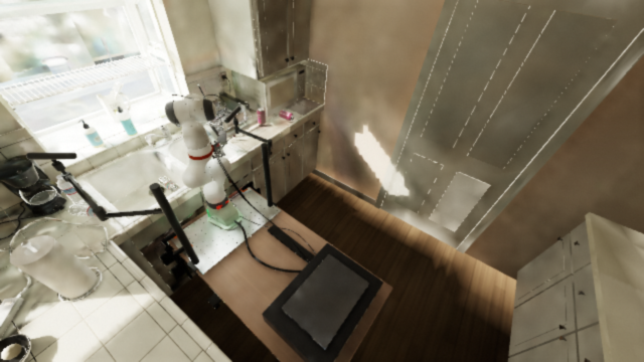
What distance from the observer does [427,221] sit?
2.459 m

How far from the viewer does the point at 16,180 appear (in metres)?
1.180

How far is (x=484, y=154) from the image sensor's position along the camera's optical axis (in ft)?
5.929

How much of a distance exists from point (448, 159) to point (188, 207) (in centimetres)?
190.9

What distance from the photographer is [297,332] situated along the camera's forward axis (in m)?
1.075

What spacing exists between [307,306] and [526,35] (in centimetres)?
179.8

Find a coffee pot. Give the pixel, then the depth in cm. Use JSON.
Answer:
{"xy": [45, 191], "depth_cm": 129.5}

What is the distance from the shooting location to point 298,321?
42.91 inches

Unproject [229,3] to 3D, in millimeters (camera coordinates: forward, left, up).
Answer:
(1607, 587, 1132)

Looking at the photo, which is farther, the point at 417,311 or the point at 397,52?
the point at 417,311

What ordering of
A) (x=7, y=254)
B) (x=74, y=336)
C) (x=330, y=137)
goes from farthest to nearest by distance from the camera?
(x=330, y=137) > (x=7, y=254) > (x=74, y=336)

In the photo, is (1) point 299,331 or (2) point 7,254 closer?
(1) point 299,331

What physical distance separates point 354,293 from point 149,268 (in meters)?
1.284

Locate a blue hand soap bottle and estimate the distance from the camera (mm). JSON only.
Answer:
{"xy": [88, 133], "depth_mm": 1507}

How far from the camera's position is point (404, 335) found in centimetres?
186.4

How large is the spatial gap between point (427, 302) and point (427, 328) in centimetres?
20.1

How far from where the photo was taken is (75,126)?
1.721 m

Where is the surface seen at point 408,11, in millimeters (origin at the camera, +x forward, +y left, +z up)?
(1607, -548, 1080)

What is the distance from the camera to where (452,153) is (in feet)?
6.378
